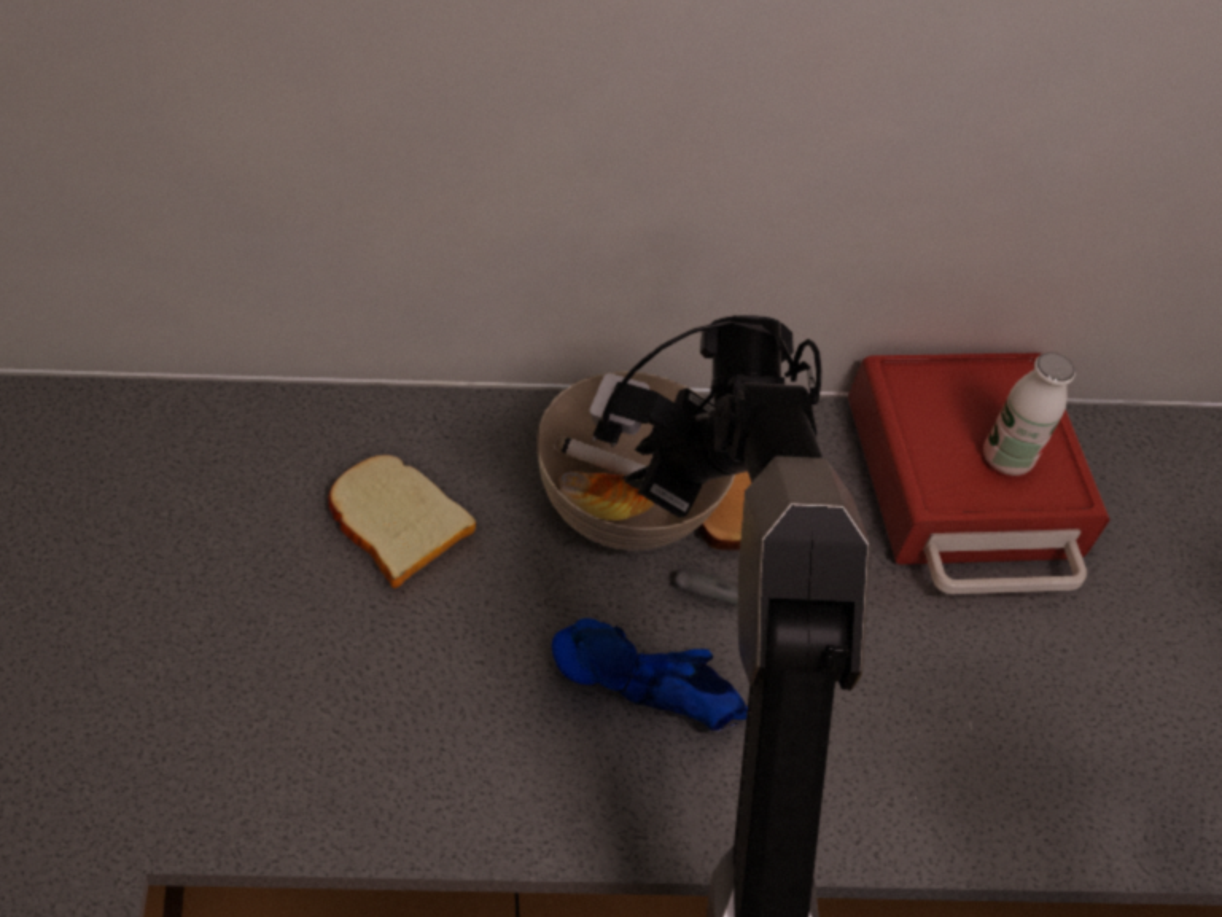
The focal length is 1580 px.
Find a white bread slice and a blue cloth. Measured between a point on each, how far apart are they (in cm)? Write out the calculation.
White bread slice: at (404, 534), depth ≈ 153.6 cm
Blue cloth: at (670, 690), depth ≈ 141.6 cm
Difference across the image ≈ 27.4 cm
Depth difference = 153.6 - 141.6 = 12.0 cm
Total distance = sqrt(difference across the image^2 + depth difference^2) = sqrt(27.4^2 + 12.0^2) = 29.9 cm
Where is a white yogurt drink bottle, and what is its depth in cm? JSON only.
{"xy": [1036, 424], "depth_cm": 148.2}
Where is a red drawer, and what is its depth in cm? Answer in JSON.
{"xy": [931, 489], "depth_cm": 153.6}
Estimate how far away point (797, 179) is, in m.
1.460
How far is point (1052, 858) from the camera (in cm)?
138.3
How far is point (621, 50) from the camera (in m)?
1.341
